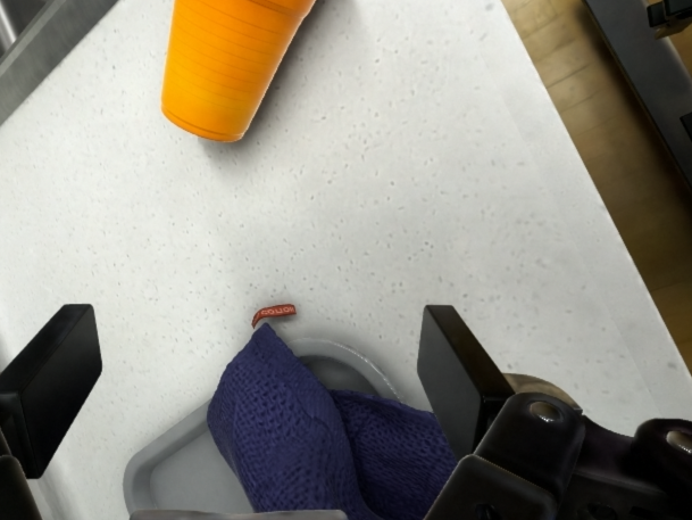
> How far must I translate sideways so my jaws align with the orange plastic cup at pixel x=217, y=7, in centimetres?
left: 2.7
> Is the gap between the fingertips and the spot at x=531, y=338 smaller than 10 centimetres? Yes or no?
no
> Quick one: depth of the orange plastic cup at pixel x=217, y=7, in centimetres?
24.5
> distance from fingertips to the spot at x=347, y=104, in centimetres?
20.0
> From the tips of the fingers, how far is it to the spot at x=332, y=175, in centimetres?
18.9
